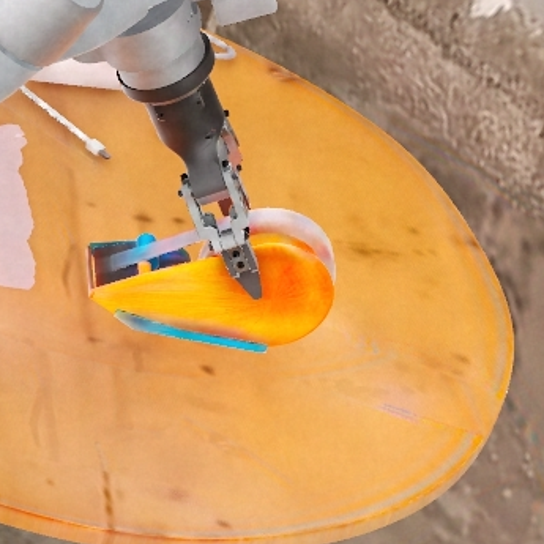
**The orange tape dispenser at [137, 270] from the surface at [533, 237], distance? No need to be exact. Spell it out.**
Sixty-one centimetres

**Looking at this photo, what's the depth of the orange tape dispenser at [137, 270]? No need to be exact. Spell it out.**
Two hundred eighty-three centimetres

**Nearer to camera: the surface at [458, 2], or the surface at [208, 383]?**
The surface at [208, 383]

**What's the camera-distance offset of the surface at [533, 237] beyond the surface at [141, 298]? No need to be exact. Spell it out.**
Fifty-three centimetres

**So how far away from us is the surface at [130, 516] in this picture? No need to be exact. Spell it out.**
Two hundred seventy-two centimetres

